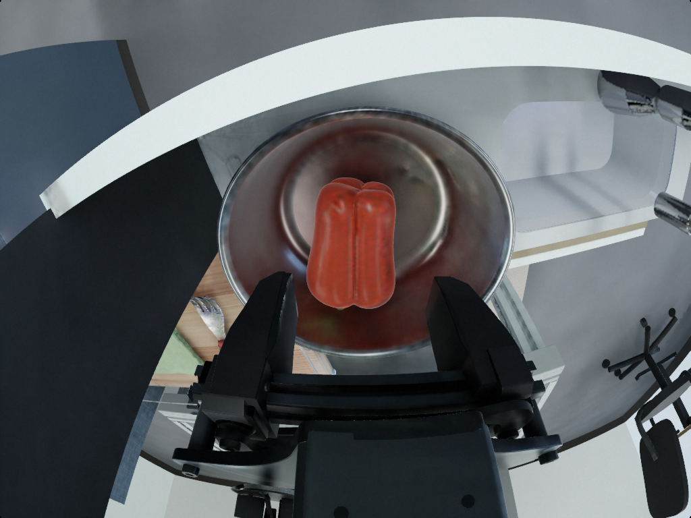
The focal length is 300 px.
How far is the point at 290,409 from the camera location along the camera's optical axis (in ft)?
0.22

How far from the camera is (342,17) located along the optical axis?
1.544 feet

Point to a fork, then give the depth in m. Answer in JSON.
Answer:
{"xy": [210, 319], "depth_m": 0.230}

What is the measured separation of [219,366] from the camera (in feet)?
0.22

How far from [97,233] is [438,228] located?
15.2cm

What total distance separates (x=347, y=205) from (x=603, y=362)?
6.593 feet

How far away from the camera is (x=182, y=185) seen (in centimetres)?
11.4

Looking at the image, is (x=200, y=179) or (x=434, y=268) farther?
(x=434, y=268)

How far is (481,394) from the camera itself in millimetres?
66

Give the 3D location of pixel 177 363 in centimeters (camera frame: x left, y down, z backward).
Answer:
(17.8, 11.1, -26.7)

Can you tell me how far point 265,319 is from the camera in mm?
80

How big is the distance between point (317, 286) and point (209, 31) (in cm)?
68.4

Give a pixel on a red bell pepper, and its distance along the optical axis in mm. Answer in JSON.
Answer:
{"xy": [352, 251], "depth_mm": 122}

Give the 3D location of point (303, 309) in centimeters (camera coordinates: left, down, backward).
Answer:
(2.2, 2.6, -15.2)

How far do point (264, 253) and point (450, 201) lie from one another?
0.10m

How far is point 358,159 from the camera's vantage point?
5.27 inches

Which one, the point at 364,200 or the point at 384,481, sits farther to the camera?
the point at 364,200

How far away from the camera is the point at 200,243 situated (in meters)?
0.12

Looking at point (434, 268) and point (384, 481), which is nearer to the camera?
point (384, 481)
